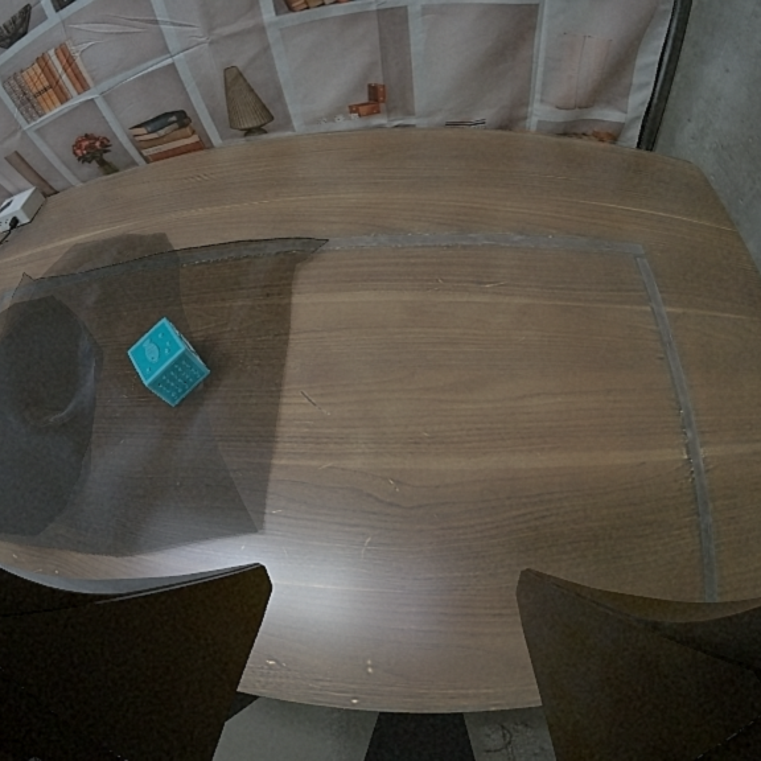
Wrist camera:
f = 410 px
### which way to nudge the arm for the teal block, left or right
left

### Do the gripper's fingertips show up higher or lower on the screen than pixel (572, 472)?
lower

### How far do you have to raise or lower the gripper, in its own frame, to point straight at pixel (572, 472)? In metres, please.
0.120 down

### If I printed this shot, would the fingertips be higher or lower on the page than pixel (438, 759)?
higher

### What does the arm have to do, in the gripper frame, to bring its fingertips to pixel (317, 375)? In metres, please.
0.092 to the left; 0.059 down; 0.279 forward

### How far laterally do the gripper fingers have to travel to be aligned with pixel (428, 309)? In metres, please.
0.015 to the right

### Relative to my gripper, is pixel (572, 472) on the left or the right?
right

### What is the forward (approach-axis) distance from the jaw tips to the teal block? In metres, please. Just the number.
0.241

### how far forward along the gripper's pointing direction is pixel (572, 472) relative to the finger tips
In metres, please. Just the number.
0.206

